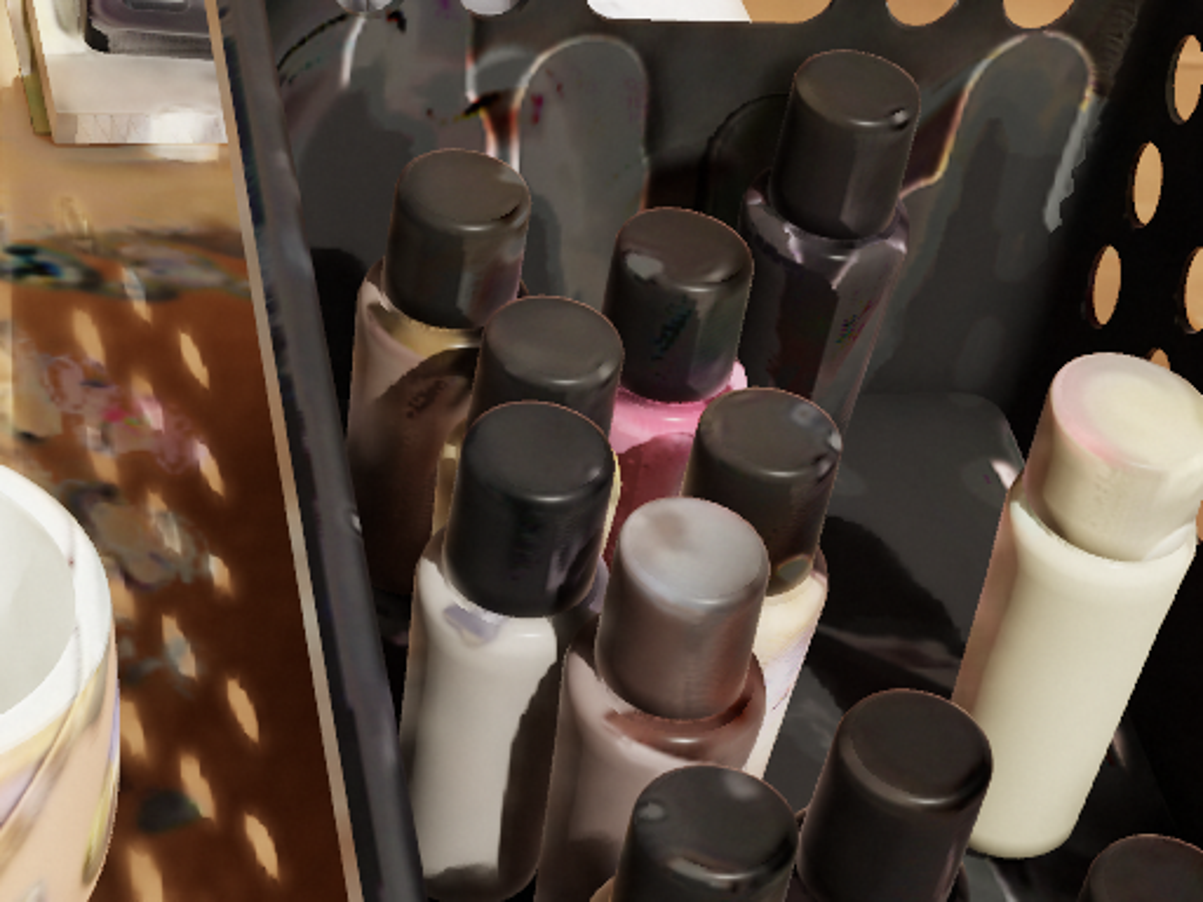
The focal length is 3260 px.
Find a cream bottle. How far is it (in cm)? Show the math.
Location: (1046, 647)
Edge pixels: (966, 649), (1127, 699)
Size in the image = √((1127 − 966)² + (699 − 649)²) = 169 px
True size ≈ 2.7 cm
Distance = focal length × true size / size in the image = 3260 × 2.7 / 169 = 52.1 cm
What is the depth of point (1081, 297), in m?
0.618
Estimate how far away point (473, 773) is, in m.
0.502
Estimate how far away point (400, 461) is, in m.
0.553
